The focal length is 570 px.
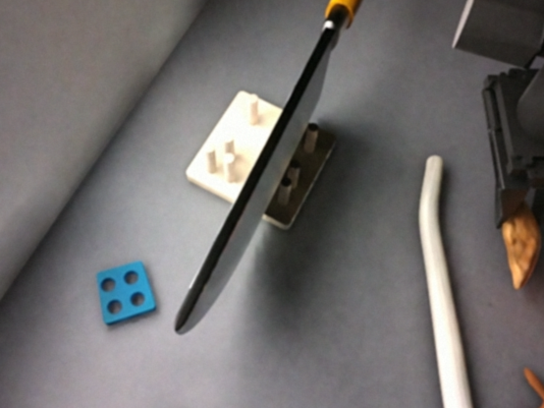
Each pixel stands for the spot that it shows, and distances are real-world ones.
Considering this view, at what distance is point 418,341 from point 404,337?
0.012m

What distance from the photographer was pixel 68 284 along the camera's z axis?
18.82 inches

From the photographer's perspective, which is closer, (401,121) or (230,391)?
(230,391)

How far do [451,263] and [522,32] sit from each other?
0.223 metres

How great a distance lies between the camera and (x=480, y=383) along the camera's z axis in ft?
1.512

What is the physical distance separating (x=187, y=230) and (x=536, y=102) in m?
0.298

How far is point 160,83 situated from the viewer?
57.3 centimetres

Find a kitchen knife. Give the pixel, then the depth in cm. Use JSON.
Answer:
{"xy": [309, 89], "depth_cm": 42.9}

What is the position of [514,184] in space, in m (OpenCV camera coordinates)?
(0.185, -0.015, 0.434)

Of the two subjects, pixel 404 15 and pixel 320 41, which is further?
pixel 404 15

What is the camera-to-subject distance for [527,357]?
0.472 metres

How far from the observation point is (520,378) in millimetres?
465

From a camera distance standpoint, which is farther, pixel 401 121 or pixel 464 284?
pixel 401 121

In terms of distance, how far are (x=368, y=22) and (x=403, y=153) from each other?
168 millimetres

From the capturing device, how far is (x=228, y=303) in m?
0.478

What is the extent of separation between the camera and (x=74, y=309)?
18.48 inches

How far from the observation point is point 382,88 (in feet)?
1.917

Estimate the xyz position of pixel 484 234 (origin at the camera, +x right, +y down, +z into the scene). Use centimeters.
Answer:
(19.4, 2.8, 51.9)

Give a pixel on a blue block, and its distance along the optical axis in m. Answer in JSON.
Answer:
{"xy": [117, 275], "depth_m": 0.475}
